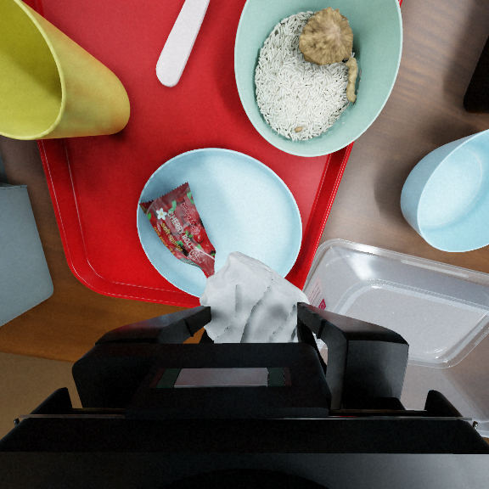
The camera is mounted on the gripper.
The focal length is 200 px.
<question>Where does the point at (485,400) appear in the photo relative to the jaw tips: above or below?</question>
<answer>In the photo, the point at (485,400) is below the jaw tips.</answer>
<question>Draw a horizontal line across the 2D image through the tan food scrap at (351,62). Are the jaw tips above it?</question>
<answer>No.</answer>
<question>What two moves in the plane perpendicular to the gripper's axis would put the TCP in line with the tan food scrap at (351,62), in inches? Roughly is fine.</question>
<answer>Shift 3 inches right and 7 inches up.</answer>
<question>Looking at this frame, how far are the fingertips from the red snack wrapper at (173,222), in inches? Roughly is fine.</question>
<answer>About 6 inches from the red snack wrapper.</answer>
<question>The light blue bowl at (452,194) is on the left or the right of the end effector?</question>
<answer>Right, as far as I can tell.</answer>
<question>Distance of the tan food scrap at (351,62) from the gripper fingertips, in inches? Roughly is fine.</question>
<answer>About 8 inches.</answer>
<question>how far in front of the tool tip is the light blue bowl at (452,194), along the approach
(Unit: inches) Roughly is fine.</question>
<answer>Roughly 4 inches.</answer>
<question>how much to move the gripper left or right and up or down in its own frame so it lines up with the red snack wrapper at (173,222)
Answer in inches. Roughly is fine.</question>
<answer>You'd move 4 inches left and 2 inches up.</answer>
